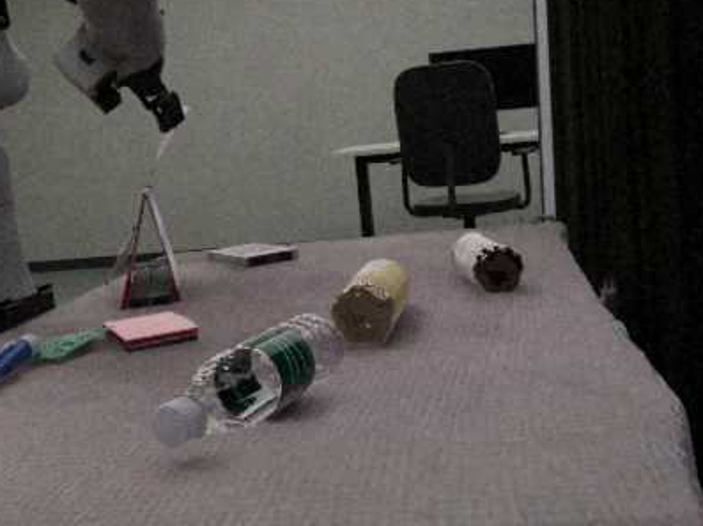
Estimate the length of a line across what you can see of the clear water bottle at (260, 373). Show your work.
True size ≈ 5.8 cm
Edges: (243, 342), (279, 408)
Size in the image = √((279 - 243)² + (408 - 342)²) = 75 px
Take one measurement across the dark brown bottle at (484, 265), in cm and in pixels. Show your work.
True size ≈ 5.5 cm
Edges: (473, 281), (501, 244)
Size in the image = √((501 - 473)² + (281 - 244)²) = 46 px
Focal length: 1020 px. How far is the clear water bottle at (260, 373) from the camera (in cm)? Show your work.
Distance = focal length · true size / size in the image = 1020 · 5.8 / 75 = 78.9 cm
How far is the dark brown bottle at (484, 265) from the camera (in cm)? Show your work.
Distance = focal length · true size / size in the image = 1020 · 5.5 / 46 = 122.0 cm
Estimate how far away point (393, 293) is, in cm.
102.4
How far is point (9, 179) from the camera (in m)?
1.516
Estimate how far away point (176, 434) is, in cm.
68.2
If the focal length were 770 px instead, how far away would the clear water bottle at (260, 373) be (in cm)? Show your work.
Distance = focal length · true size / size in the image = 770 · 5.8 / 75 = 59.5 cm
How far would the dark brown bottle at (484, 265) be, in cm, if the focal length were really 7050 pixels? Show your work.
Distance = focal length · true size / size in the image = 7050 · 5.5 / 46 = 842.9 cm
